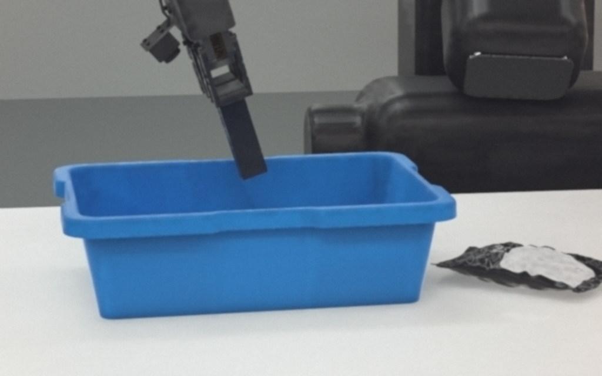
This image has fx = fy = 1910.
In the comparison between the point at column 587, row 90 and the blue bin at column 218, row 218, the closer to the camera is the blue bin at column 218, row 218.
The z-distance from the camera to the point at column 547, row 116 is 2.1 m.
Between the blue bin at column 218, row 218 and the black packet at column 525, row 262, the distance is 0.3 m.
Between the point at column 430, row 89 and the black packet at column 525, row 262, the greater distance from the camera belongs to the point at column 430, row 89.
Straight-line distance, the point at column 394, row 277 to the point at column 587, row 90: 0.6 m.
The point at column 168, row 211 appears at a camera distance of 1.7 m.
